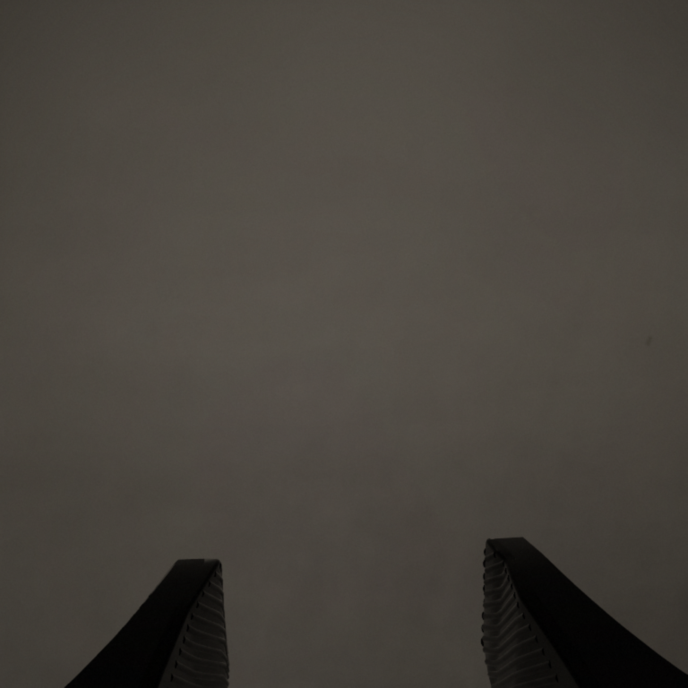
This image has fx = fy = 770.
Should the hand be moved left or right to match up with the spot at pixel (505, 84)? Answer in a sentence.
From the hand's current position, the spot at pixel (505, 84) is to the right.
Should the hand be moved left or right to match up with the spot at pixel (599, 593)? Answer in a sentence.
From the hand's current position, the spot at pixel (599, 593) is to the right.
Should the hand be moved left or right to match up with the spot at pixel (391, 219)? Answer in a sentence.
From the hand's current position, the spot at pixel (391, 219) is to the right.
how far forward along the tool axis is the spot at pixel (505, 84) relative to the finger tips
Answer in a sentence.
The along-axis distance from the fingertips to the spot at pixel (505, 84) works out to 26.9cm.
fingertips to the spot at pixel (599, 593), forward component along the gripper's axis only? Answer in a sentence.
Along where the gripper points, the separation between its tips and the spot at pixel (599, 593) is 14.3cm.
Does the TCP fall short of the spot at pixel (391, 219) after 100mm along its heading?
Yes.
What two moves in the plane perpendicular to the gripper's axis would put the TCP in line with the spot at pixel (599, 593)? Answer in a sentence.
The sideways and vertical offset from the gripper's axis to the spot at pixel (599, 593) is 9.8cm to the right and 10.5cm down.
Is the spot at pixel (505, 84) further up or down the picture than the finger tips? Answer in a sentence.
In the picture, the spot at pixel (505, 84) appears further up.
